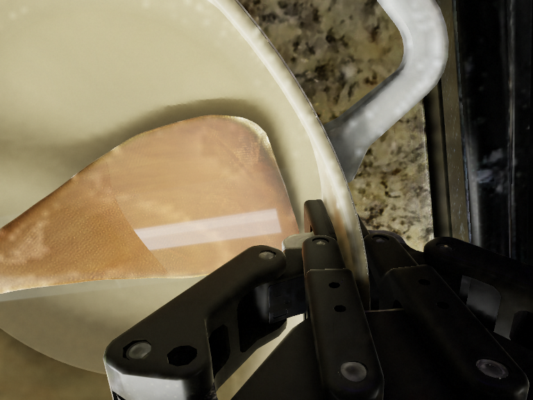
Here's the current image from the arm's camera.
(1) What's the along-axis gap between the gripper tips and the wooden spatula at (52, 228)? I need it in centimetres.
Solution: ~1.2 centimetres
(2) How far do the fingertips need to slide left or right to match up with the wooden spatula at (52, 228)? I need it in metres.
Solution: Left 0.125 metres
